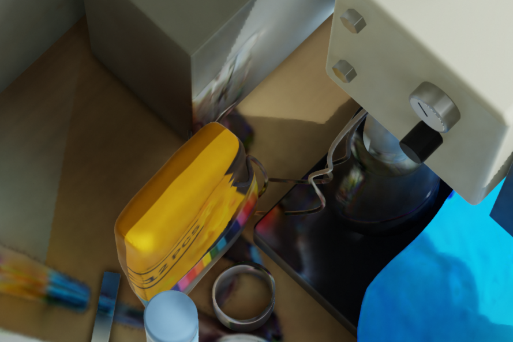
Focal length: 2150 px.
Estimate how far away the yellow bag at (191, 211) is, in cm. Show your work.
Physical span ~ 22.5 cm
Endpoints: (128, 281), (245, 152)
Apparent span = sqrt((245 - 128)**2 + (281 - 152)**2) = 174 px
Distance = focal length * physical span / apparent span = 2150 * 22.5 / 174 = 278.0 cm
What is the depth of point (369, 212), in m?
2.758
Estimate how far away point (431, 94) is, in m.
2.168
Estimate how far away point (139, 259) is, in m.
2.683
